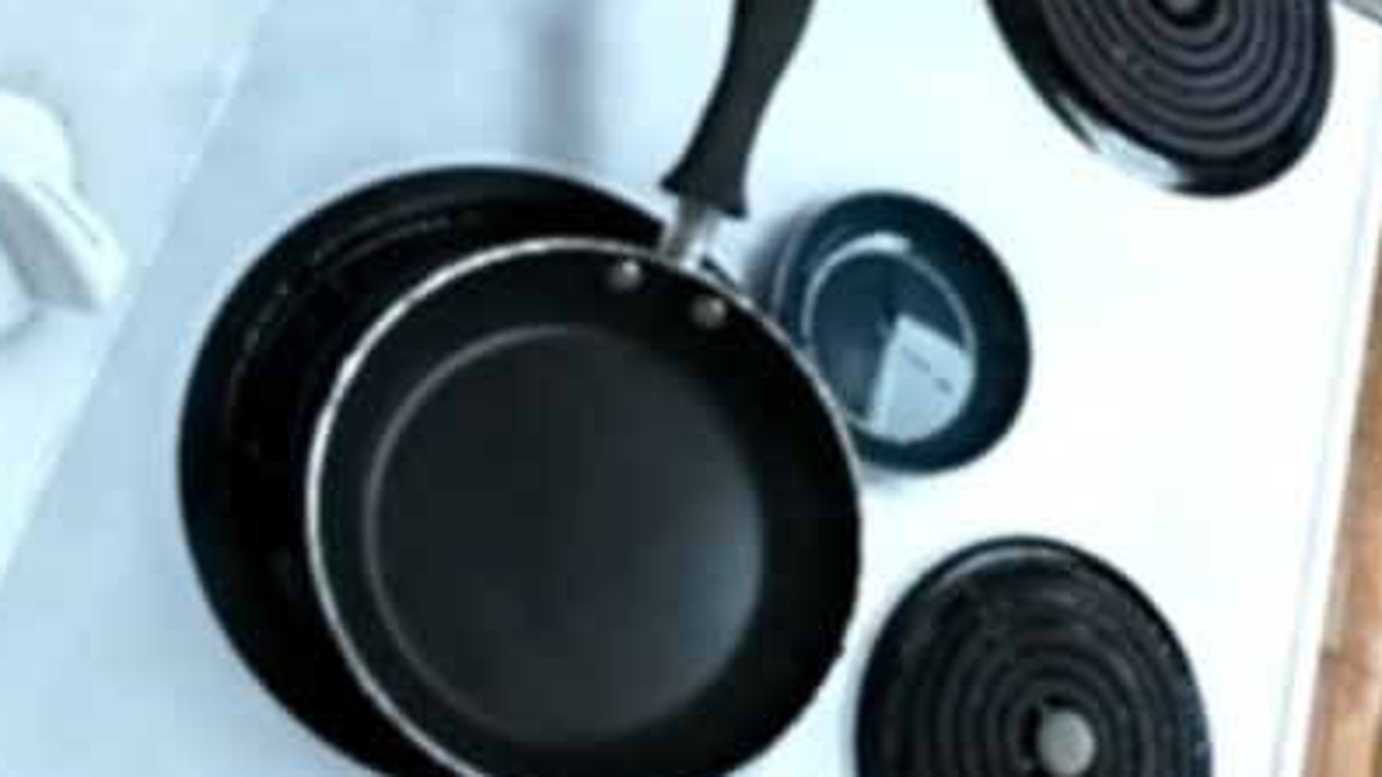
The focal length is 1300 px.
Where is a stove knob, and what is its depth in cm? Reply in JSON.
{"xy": [1, 260], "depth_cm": 26.0}
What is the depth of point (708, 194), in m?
0.478
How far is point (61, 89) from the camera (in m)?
0.282
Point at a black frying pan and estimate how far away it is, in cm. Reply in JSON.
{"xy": [586, 470], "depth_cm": 49.2}
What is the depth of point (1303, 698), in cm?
63.1
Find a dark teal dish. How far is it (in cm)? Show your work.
Position in the image: (869, 299)
Opposite edges: (834, 200), (986, 457)
Span in the image = sqrt((986 - 834)^2 + (457 - 200)^2) = 299 px
Real span: about 12.8 cm
Distance = focal length * real span / span in the image = 1300 * 12.8 / 299 = 55.7 cm
